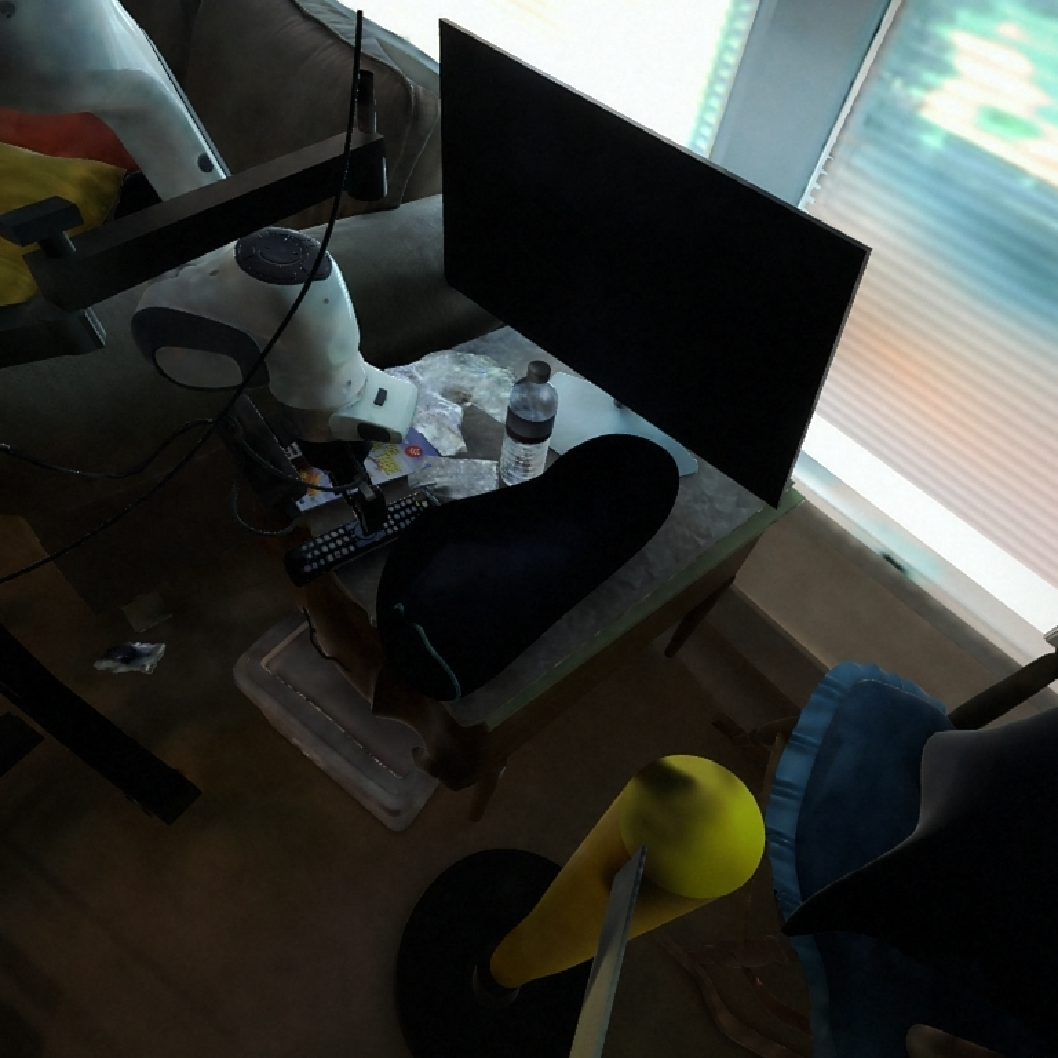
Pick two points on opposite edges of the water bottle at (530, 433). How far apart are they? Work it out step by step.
Real span ≈ 6.0 cm
Edges: (505, 428), (550, 437)
Span in the image = √((550 − 505)² + (437 − 428)²) = 46 px
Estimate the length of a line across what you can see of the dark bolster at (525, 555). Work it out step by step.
Real span ≈ 16.2 cm
Edges: (474, 496), (571, 607)
Span in the image = √((571 − 474)² + (607 − 496)²) = 147 px
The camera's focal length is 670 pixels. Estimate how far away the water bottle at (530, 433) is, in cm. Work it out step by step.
Depth = focal length × real span ÷ span in the image = 670 × 6.0 ÷ 46 = 87.4 cm
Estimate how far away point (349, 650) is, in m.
0.911
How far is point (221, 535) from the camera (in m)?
1.351
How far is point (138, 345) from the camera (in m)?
0.545
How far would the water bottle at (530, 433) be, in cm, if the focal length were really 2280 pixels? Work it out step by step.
Depth = focal length × real span ÷ span in the image = 2280 × 6.0 ÷ 46 = 297.4 cm
